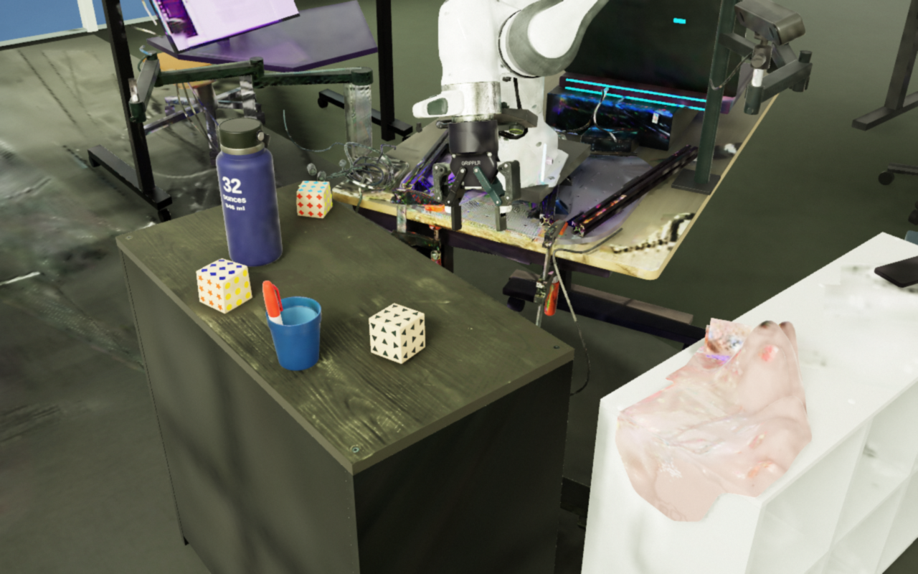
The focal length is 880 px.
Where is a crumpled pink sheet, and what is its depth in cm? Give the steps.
Location: (661, 444)
Edge pixels: (645, 500), (797, 345)
Span in pixels = √((797 − 645)² + (500 − 345)²) = 217 px
Real span ≈ 33.9 cm
Depth = focal length × real span / span in pixels = 880 × 33.9 / 217 = 137.5 cm
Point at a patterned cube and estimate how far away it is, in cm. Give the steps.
Location: (230, 283)
Edge pixels: (198, 289), (249, 281)
Span in pixels = √((249 − 198)² + (289 − 281)²) = 52 px
Real span ≈ 7.9 cm
Depth = focal length × real span / span in pixels = 880 × 7.9 / 52 = 133.7 cm
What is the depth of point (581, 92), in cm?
203.9
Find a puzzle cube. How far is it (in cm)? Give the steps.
Location: (390, 330)
Edge pixels: (396, 304), (398, 362)
Span in pixels = √((398 − 396)² + (362 − 304)²) = 58 px
Real span ≈ 8.8 cm
Depth = focal length × real span / span in pixels = 880 × 8.8 / 58 = 133.5 cm
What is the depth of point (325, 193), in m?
1.627
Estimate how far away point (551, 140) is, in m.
1.721
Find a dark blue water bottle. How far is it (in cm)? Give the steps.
Location: (259, 204)
Edge pixels: (222, 207), (277, 201)
Span in pixels = √((277 − 222)² + (207 − 201)²) = 55 px
Real span ≈ 8.9 cm
Depth = focal length × real span / span in pixels = 880 × 8.9 / 55 = 142.4 cm
